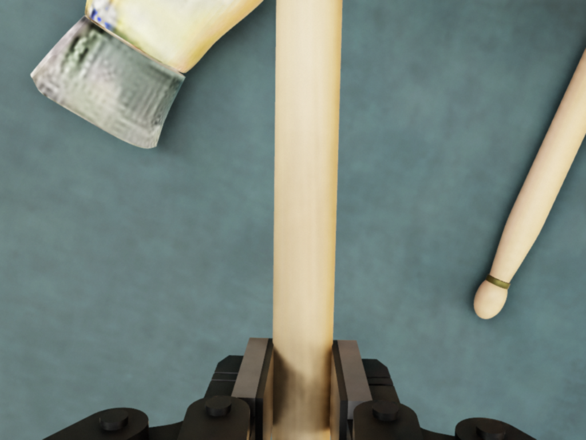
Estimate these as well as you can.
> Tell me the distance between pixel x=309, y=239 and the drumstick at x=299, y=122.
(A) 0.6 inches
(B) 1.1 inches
B
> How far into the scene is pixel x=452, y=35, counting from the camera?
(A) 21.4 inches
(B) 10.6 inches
B
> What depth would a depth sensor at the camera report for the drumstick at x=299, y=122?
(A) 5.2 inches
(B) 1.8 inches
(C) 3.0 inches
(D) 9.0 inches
A
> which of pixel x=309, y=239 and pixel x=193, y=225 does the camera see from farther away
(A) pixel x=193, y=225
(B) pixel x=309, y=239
A
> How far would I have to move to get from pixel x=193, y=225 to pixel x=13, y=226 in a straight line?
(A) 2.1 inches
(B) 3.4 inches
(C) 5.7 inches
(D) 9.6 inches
B
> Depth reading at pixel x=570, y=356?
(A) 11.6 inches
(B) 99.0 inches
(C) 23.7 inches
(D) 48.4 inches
A
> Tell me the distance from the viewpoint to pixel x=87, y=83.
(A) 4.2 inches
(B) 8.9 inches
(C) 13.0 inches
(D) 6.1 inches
B
